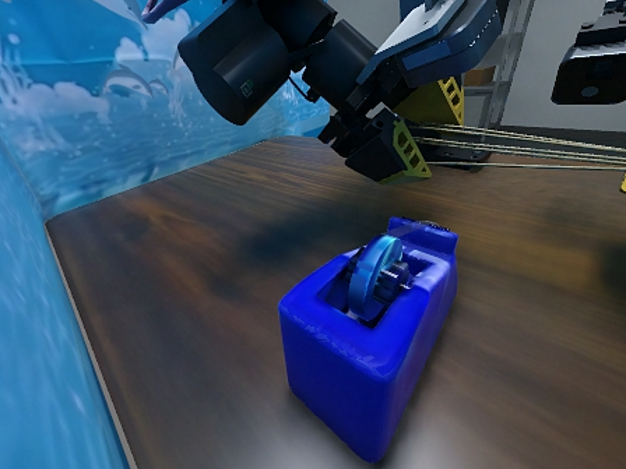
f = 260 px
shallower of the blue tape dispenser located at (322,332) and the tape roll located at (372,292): blue tape dispenser
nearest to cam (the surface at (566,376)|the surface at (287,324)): surface at (287,324)
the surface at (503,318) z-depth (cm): 21
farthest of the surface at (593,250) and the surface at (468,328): surface at (593,250)
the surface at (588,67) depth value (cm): 22
